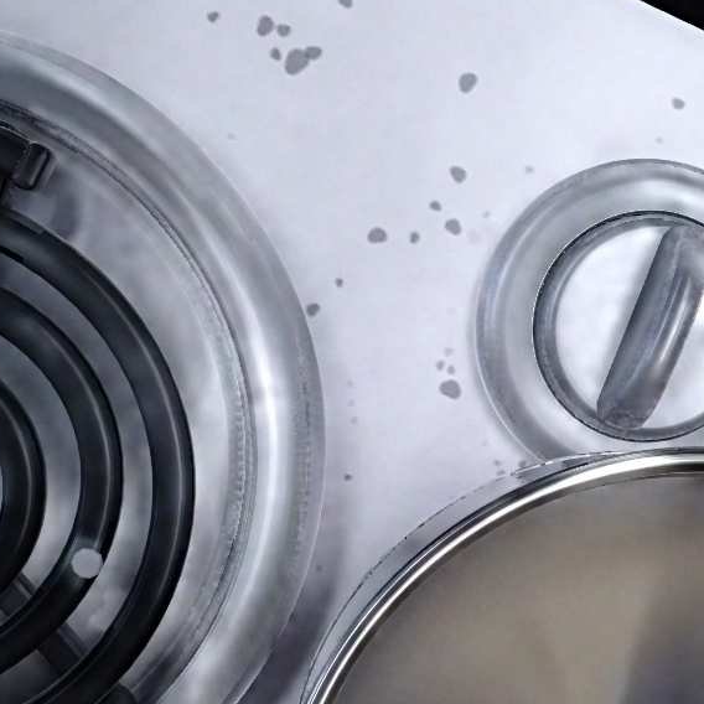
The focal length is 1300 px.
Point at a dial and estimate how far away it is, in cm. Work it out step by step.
Location: (663, 341)
Opposite edges: (647, 214), (647, 440)
Size in the image = 440 - 214 = 226 px
True size ~ 3.5 cm
Distance from the camera = focal length * true size / size in the image = 1300 * 3.5 / 226 = 20.1 cm
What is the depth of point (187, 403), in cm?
20.7
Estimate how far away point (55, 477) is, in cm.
20.8
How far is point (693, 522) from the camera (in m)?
0.174
